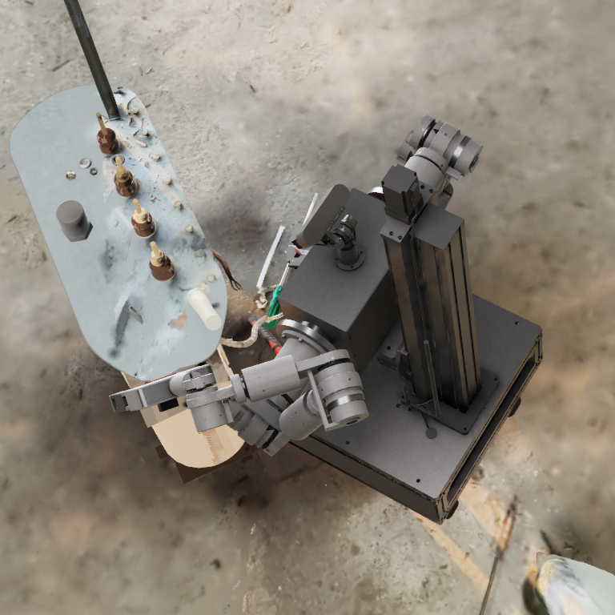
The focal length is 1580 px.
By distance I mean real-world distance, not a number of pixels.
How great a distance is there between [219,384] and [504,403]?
0.731m

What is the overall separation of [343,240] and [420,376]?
437mm

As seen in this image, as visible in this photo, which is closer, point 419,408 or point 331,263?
point 331,263

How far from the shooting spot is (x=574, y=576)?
3.935 m

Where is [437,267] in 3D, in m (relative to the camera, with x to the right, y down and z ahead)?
(0.261, -0.081, 3.177)

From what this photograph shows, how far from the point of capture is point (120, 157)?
12.415ft

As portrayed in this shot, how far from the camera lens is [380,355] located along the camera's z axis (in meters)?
3.646

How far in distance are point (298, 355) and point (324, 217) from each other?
1.033 ft

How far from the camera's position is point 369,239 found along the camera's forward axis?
137.77 inches

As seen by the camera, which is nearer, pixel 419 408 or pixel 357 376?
pixel 357 376

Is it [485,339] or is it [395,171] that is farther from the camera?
[485,339]

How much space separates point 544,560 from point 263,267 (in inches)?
46.56

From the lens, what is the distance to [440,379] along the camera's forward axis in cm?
370.4

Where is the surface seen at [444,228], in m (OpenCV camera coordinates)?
(0.267, -0.154, 3.093)

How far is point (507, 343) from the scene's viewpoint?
385.9cm

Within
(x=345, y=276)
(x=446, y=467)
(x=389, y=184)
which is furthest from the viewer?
(x=446, y=467)

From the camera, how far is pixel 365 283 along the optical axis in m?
3.450

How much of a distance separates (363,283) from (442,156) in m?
0.401

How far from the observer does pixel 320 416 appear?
3.190 meters

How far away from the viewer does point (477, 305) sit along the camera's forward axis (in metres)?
3.918

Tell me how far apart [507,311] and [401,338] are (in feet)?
1.247

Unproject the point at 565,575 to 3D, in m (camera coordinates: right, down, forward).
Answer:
(0.642, 0.666, 3.935)

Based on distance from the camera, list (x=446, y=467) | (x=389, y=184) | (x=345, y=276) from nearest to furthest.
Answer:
(x=389, y=184), (x=345, y=276), (x=446, y=467)
